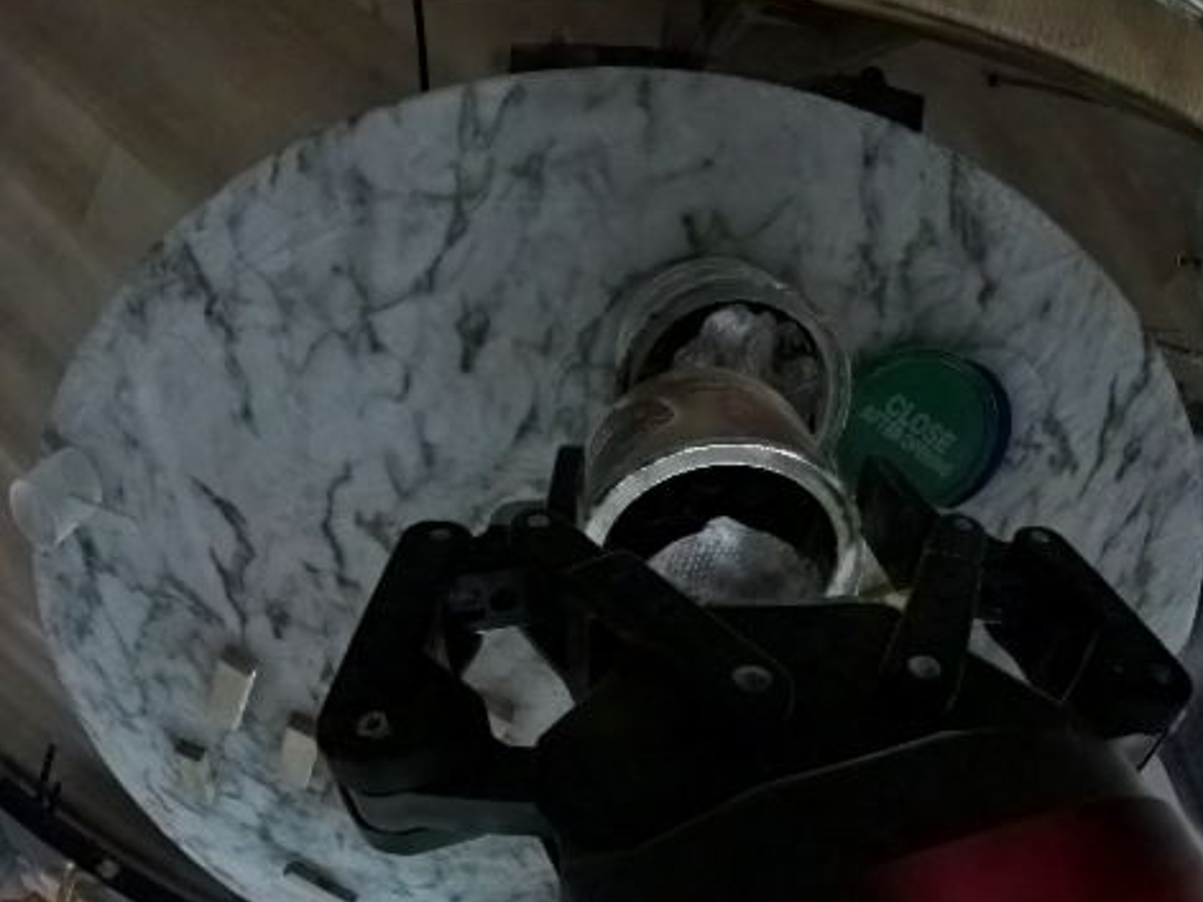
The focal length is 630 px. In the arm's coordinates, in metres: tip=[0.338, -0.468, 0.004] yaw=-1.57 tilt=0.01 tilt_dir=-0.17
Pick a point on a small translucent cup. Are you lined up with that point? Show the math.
Small translucent cup: pixel (57, 504)
Where the gripper would land: (714, 443)
Error right in the image ≈ -0.347 m
Error up in the image ≈ -0.070 m
Image right, in the arm's axes = (cos(yaw), sin(yaw)) = (cos(-1.57), sin(-1.57)) = (0.001, -1.000)
Image up, in the arm's axes = (-sin(yaw), cos(yaw)) = (1.000, 0.001)
Move = error right × image right + error up × image up = -0.347 × (0.001, -1.000) + (-0.070) × (1.000, 0.001) = (-0.070, 0.347) m
Target = tip + move = (0.338, -0.468) + (-0.070, 0.347) = (0.268, -0.121) m
Length of the move = √((-0.070)² + 0.347²) = 0.354 m
Lined up (within 0.02 m)? 0.354 ≥ 0.02, so no
